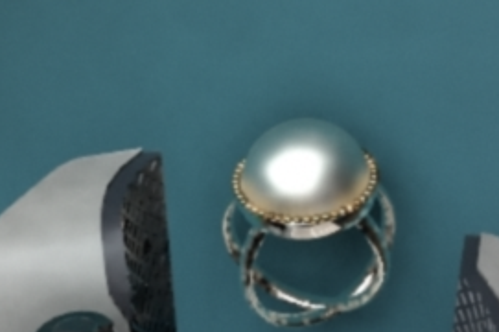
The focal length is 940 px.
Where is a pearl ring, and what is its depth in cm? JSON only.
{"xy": [293, 185], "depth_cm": 15.2}
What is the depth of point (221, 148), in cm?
17.5
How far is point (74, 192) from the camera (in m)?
0.116
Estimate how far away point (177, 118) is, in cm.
17.2
